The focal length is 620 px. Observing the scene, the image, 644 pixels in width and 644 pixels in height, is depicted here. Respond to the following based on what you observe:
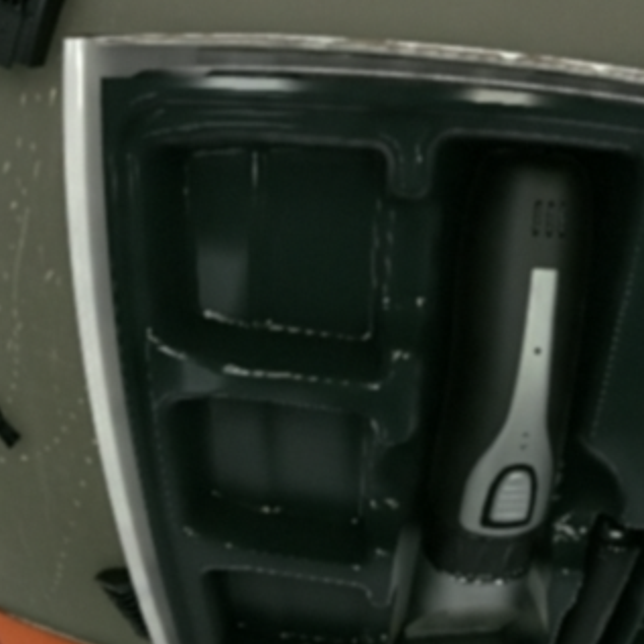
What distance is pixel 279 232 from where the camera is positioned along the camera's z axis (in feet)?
0.480

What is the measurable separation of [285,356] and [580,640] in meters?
0.135

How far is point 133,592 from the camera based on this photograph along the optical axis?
0.259m

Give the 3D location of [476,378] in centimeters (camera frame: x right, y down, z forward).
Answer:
(3.7, 1.4, 14.5)

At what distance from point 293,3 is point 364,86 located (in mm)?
67

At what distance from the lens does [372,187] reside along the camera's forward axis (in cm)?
13.7

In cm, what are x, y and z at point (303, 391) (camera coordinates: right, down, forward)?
(-0.4, 1.6, 14.3)

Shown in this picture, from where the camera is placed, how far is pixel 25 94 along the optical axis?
0.183 meters

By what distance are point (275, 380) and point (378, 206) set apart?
0.047 m

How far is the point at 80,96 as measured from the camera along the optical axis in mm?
115

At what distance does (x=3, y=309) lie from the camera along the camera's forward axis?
221 millimetres

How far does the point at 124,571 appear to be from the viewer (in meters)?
0.263

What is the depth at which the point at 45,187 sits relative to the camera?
196 mm

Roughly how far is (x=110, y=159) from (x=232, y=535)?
109 millimetres

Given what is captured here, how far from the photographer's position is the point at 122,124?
12.3 centimetres

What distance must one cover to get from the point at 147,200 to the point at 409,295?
0.064 metres

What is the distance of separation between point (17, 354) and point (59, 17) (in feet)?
0.422

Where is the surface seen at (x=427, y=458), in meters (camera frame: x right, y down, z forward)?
(0.031, 0.041, 0.180)
